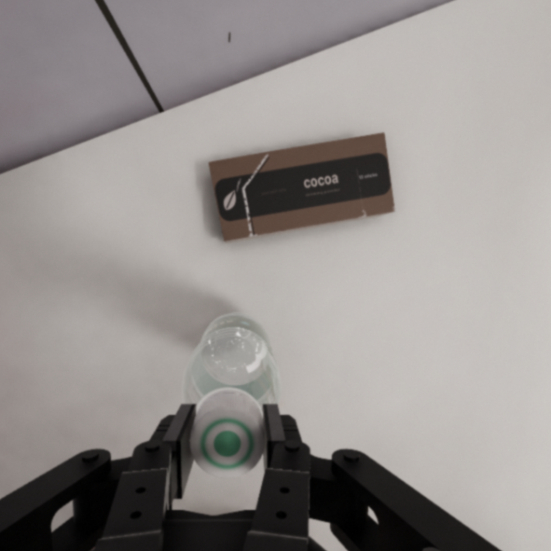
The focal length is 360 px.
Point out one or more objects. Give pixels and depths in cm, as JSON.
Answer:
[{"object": "brown box", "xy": [326, 199], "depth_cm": 31.6}, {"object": "clear water bottle", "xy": [221, 349], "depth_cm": 18.7}]

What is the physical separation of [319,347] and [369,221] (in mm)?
131

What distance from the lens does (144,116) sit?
0.347m

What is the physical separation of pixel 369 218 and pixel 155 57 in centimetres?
22.3

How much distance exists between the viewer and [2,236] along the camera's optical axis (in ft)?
1.069

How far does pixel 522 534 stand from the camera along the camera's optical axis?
0.384m

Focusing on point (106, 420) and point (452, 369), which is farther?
point (452, 369)

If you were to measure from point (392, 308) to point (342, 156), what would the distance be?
152 mm

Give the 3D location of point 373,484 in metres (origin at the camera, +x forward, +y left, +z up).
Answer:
(0.099, -0.027, -0.059)

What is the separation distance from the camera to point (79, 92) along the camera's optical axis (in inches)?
10.74

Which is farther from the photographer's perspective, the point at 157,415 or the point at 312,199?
the point at 157,415

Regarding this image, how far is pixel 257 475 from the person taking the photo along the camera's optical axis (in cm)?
35.7

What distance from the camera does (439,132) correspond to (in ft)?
1.172

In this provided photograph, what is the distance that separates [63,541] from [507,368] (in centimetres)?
40.5

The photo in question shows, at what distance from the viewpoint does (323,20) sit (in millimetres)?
312

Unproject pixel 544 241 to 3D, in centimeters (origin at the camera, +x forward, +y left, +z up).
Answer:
(37.1, -25.9, 3.1)

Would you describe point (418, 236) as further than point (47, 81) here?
Yes

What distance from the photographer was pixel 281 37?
0.311 m
